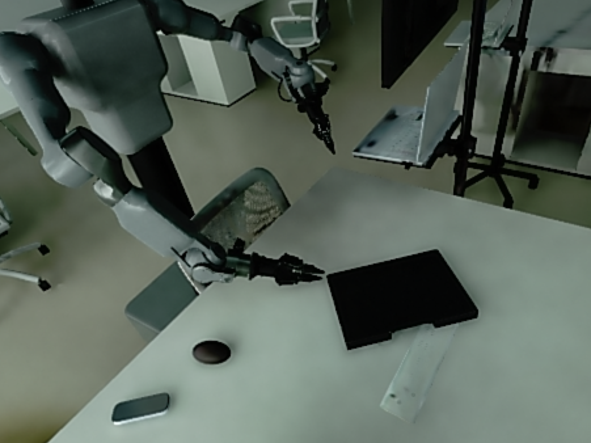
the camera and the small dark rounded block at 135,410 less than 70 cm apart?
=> no
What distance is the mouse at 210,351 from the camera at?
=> 94.8 cm
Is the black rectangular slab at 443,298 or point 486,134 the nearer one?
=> the black rectangular slab at 443,298
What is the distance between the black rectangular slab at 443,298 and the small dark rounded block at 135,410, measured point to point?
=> 74.9 cm
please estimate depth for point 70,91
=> 109.4 cm
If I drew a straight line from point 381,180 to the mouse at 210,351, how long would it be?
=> 82.7 cm
